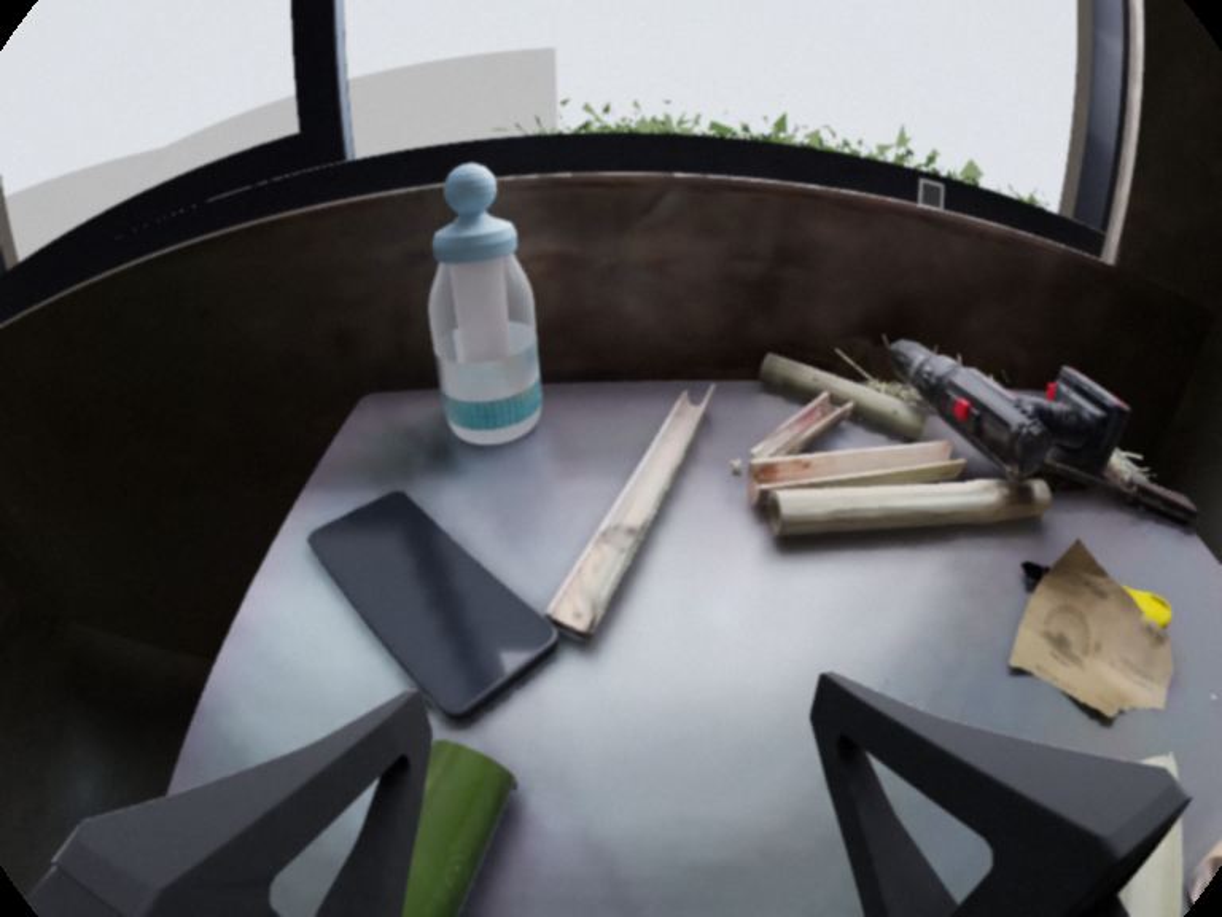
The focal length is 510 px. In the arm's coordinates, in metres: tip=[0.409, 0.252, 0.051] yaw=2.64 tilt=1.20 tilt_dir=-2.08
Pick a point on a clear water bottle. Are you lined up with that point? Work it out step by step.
Clear water bottle: at (470, 328)
Spot straight below the gripper: (618, 833)
Error right in the image ≈ -0.094 m
Error up in the image ≈ 0.290 m
Image right, in the arm's axes = (cos(yaw), sin(yaw)) = (cos(2.64), sin(2.64)) = (-0.877, 0.481)
Image up, in the arm's axes = (-sin(yaw), cos(yaw)) = (-0.481, -0.877)
Move = error right × image right + error up × image up = -0.094 × (-0.877, 0.481) + 0.290 × (-0.481, -0.877) = (-0.057, -0.300) m
Target = tip + move = (0.409, 0.252) + (-0.057, -0.300) = (0.352, -0.048) m
Distance to move = √((-0.057)² + (-0.300)²) = 0.305 m
Lined up (within 0.02 m)? 0.305 ≥ 0.02, so no
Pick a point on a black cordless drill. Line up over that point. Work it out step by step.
Black cordless drill: at (1028, 422)
Spot straight below the gripper: (618, 833)
Error right in the image ≈ 0.322 m
Error up in the image ≈ 0.195 m
Image right, in the arm's axes = (cos(yaw), sin(yaw)) = (cos(2.64), sin(2.64)) = (-0.877, 0.481)
Image up, in the arm's axes = (-sin(yaw), cos(yaw)) = (-0.481, -0.877)
Move = error right × image right + error up × image up = 0.322 × (-0.877, 0.481) + 0.195 × (-0.481, -0.877) = (-0.376, -0.016) m
Target = tip + move = (0.409, 0.252) + (-0.376, -0.016) = (0.033, 0.236) m
Distance to move = √((-0.376)² + (-0.016)²) = 0.376 m
Lined up before moving (within 0.02 m)? 0.376 ≥ 0.02, so no
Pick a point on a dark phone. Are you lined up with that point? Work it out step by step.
Dark phone: at (478, 623)
Spot straight below the gripper: (618, 833)
Error right in the image ≈ -0.072 m
Error up in the image ≈ 0.112 m
Image right, in the arm's axes = (cos(yaw), sin(yaw)) = (cos(2.64), sin(2.64)) = (-0.877, 0.481)
Image up, in the arm's axes = (-sin(yaw), cos(yaw)) = (-0.481, -0.877)
Move = error right × image right + error up × image up = -0.072 × (-0.877, 0.481) + 0.112 × (-0.481, -0.877) = (0.009, -0.133) m
Target = tip + move = (0.409, 0.252) + (0.009, -0.133) = (0.418, 0.119) m
Distance to move = √(0.009² + (-0.133)²) = 0.133 m
Lined up (within 0.02 m)? 0.133 ≥ 0.02, so no
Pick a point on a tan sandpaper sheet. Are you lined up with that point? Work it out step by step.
Tan sandpaper sheet: at (1103, 663)
Spot straight below the gripper: (618, 833)
Error right in the image ≈ 0.330 m
Error up in the image ≈ 0.025 m
Image right, in the arm's axes = (cos(yaw), sin(yaw)) = (cos(2.64), sin(2.64)) = (-0.877, 0.481)
Image up, in the arm's axes = (-sin(yaw), cos(yaw)) = (-0.481, -0.877)
Move = error right × image right + error up × image up = 0.330 × (-0.877, 0.481) + 0.025 × (-0.481, -0.877) = (-0.301, 0.137) m
Target = tip + move = (0.409, 0.252) + (-0.301, 0.137) = (0.108, 0.389) m
Distance to move = √((-0.301)² + 0.137²) = 0.331 m
Lined up (within 0.02 m)? 0.331 ≥ 0.02, so no
